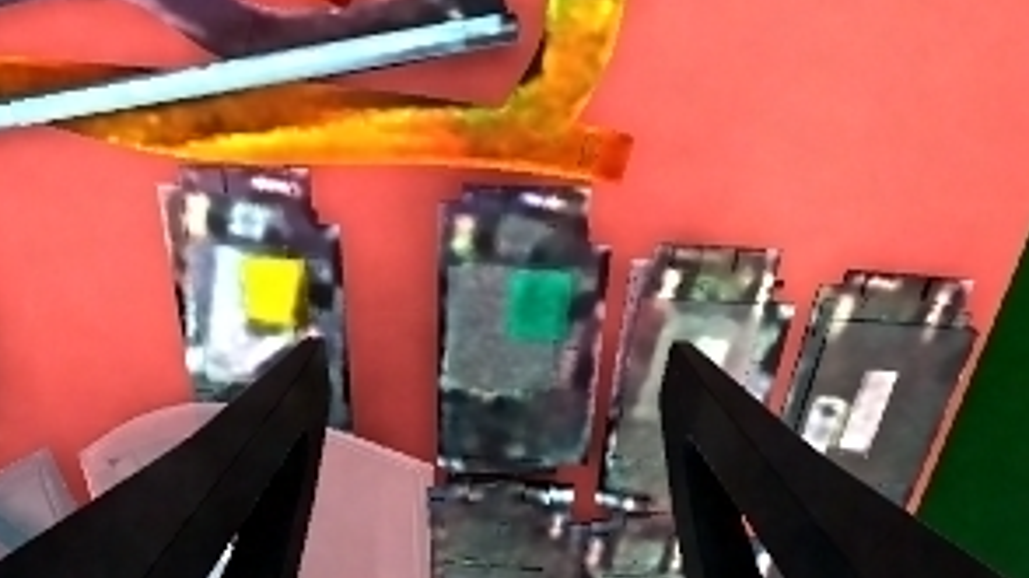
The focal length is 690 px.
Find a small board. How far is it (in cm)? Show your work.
Pixel: (505, 418)
Endpoints: (438, 327), (601, 331)
Size in pixels = √((601 − 438)² + (331 − 327)²) = 163 px
Physical size ≈ 4.6 cm
Depth = focal length × physical size / size in pixels = 690 × 4.6 / 163 = 19.5 cm
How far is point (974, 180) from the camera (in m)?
0.18
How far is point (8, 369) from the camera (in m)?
0.20
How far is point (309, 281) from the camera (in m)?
0.19
